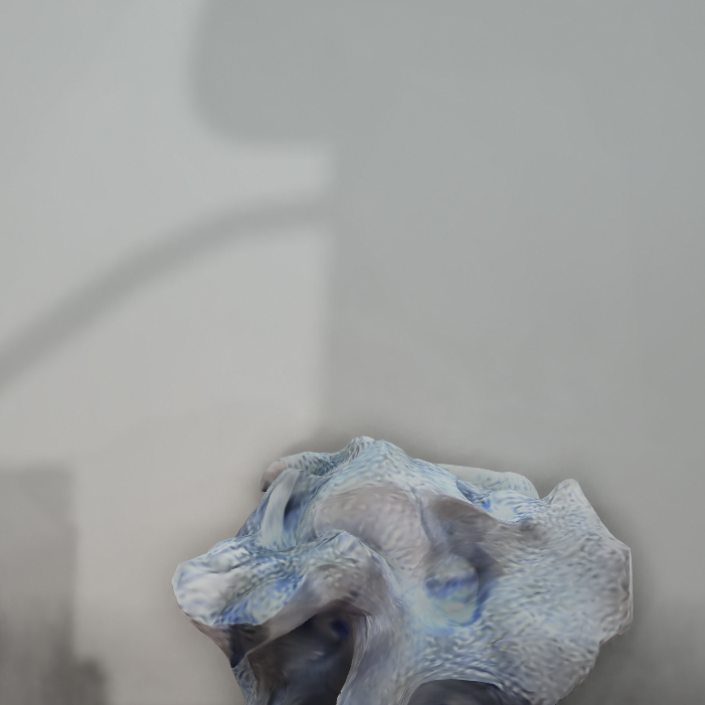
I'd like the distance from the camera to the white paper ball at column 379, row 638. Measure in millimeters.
Approx. 68 mm

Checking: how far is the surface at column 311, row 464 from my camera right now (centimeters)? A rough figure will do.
Approx. 9 cm

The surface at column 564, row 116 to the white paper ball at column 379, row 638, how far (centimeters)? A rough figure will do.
Approx. 6 cm

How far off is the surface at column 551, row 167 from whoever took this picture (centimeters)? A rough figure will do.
Approx. 10 cm

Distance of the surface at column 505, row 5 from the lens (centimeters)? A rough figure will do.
Approx. 10 cm

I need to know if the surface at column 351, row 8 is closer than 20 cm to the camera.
Yes

